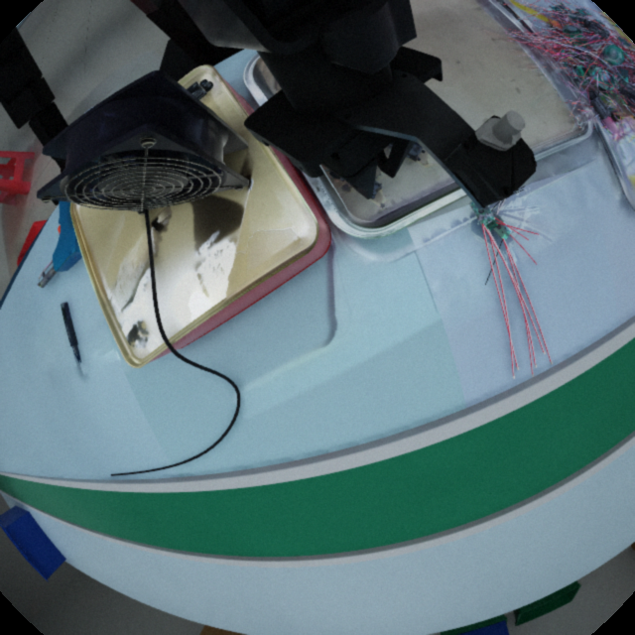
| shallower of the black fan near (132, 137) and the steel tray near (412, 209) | The black fan. |
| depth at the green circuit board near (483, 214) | 22.1 cm. |
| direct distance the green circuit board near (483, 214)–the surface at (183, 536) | 66.8 cm. |
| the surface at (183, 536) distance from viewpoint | 39.2 cm. |
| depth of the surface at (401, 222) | 23.2 cm. |
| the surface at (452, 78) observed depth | 20.9 cm. |
